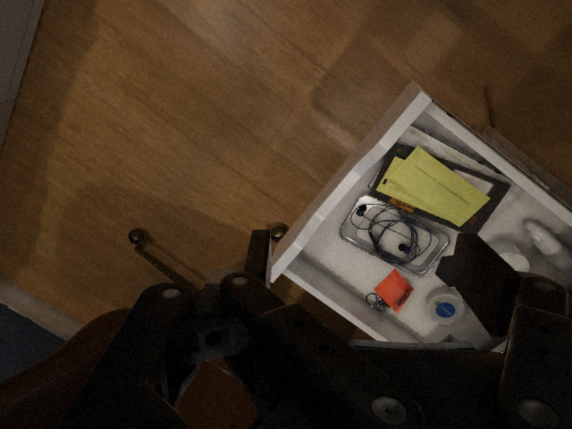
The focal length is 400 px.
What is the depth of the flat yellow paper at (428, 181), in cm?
58.2
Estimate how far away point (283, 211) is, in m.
1.318
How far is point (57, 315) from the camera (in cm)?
168.3
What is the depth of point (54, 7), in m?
1.181
